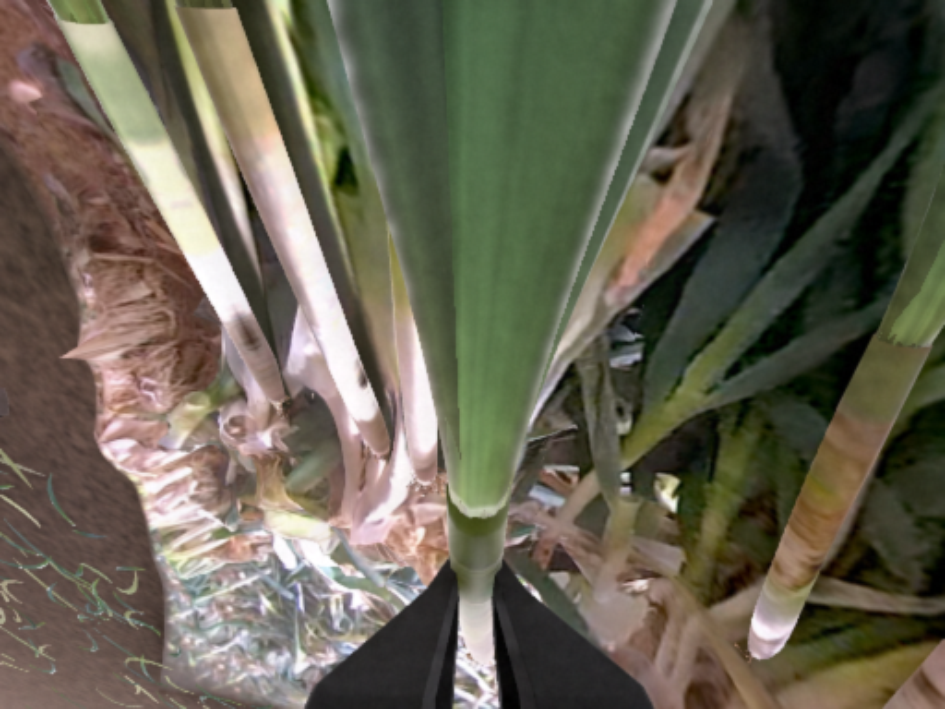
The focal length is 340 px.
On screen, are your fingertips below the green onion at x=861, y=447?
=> yes
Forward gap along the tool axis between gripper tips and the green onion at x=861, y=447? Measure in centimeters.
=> roughly 2.9 cm
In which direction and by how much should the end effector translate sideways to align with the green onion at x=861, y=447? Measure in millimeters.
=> right: 174 mm
